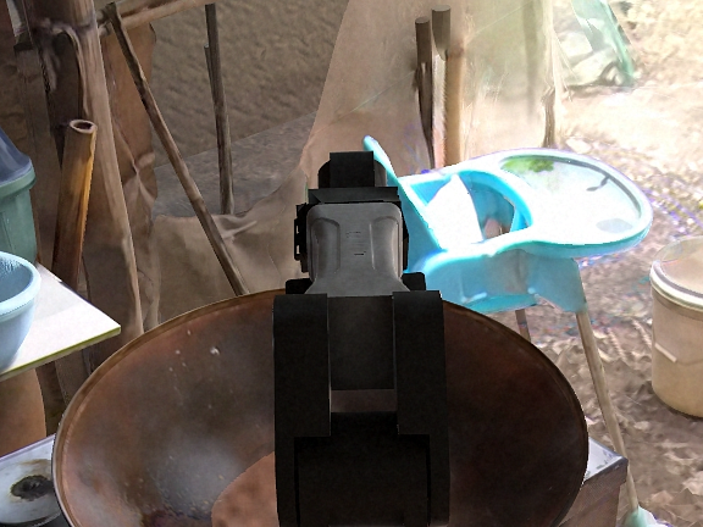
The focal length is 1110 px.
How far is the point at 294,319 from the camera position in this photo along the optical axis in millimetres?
580

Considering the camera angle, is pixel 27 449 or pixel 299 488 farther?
pixel 27 449

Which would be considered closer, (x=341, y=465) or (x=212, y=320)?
(x=341, y=465)

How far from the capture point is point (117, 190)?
1.674m

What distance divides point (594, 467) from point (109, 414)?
1.706ft

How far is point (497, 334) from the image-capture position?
1.248 metres

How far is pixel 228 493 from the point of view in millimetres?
1204

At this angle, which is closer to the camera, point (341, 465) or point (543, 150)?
point (341, 465)

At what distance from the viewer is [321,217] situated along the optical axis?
29.25 inches

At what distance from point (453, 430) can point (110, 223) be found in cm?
68.9

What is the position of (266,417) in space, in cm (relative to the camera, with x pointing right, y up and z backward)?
(-9.8, -17.8, -128.0)

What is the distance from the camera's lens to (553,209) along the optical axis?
6.869 feet

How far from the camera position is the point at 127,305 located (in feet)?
5.699

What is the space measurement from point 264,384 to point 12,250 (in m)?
0.477

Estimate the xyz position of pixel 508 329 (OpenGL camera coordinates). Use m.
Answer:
(0.174, -0.074, -1.240)

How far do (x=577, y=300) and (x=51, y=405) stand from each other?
990mm

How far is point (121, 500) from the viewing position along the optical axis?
110.6 cm
